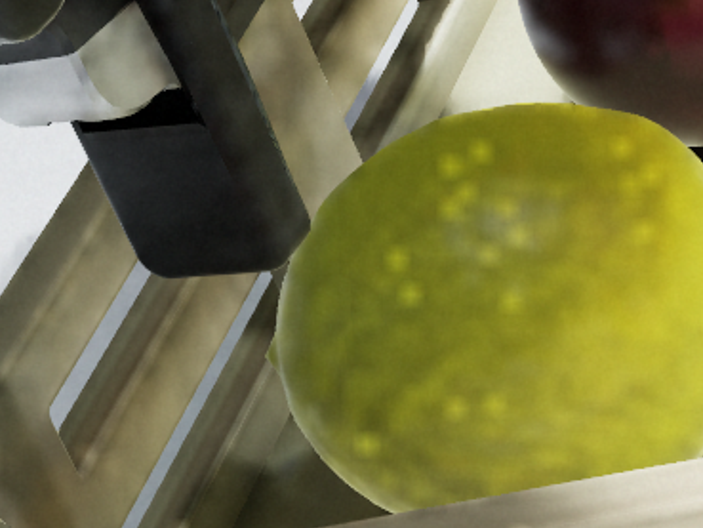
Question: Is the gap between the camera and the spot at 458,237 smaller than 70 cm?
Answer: yes

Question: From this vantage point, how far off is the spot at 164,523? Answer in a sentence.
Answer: The camera is 48.7 cm from the spot at 164,523.

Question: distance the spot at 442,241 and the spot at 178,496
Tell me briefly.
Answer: Roughly 7.6 cm.

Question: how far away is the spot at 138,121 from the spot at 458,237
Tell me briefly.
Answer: Just about 4.2 cm.

